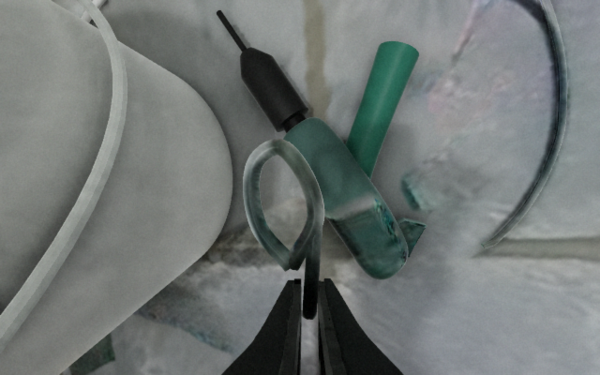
1. Depth order question: does the green power drill seen at <352, 171> come after the looped rod seen at <310, 249> going away from the camera? (yes/no)
yes
2. The dark cable seen at <561, 126> — depth, in millimetres?
222 mm
3. Camera-to-point <405, 195> range, in millimetres?
255 mm
4. What's the camera's distance to point <253, 170>, in millimetres?
95 mm
5. How far from the camera would you say point <82, 49> is, in millimetres?
130 mm
6. Check the photo: how much farther is point <116, 345> than point <221, 73>, in millimetres?
67 mm
7. Straight-line distance, the green power drill seen at <352, 171> to point <116, 345>, in millimetres?
404 mm
